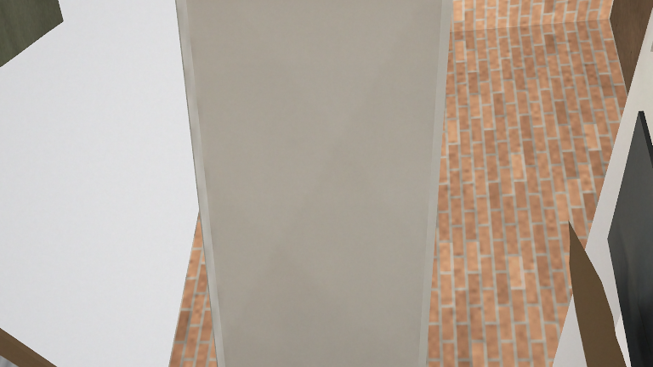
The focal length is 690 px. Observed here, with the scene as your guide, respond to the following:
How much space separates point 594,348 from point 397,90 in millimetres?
370

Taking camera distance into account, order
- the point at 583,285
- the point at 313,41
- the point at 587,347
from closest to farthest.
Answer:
the point at 313,41, the point at 587,347, the point at 583,285

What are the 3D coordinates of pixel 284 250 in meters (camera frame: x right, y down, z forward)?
(-0.003, 0.005, 0.054)

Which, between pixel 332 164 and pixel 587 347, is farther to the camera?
pixel 587 347

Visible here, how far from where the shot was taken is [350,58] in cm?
4.7

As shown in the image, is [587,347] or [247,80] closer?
[247,80]

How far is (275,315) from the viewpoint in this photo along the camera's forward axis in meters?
0.057

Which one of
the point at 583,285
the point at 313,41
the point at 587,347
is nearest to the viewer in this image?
the point at 313,41

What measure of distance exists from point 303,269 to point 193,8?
0.022 m

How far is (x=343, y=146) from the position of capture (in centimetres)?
5.0

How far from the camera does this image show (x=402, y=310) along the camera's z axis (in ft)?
0.186

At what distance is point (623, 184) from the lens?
467 mm

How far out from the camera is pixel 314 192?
0.051 meters

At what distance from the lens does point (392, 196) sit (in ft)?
0.169

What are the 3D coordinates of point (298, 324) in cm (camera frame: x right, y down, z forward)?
(-0.2, 1.2, 5.7)

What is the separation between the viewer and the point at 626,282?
45.7 centimetres

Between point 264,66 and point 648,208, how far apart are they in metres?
0.409

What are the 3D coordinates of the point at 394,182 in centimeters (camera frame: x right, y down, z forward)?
(0.5, 0.0, 5.1)

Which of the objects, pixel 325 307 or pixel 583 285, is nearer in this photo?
pixel 325 307

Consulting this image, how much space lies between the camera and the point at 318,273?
0.180 ft
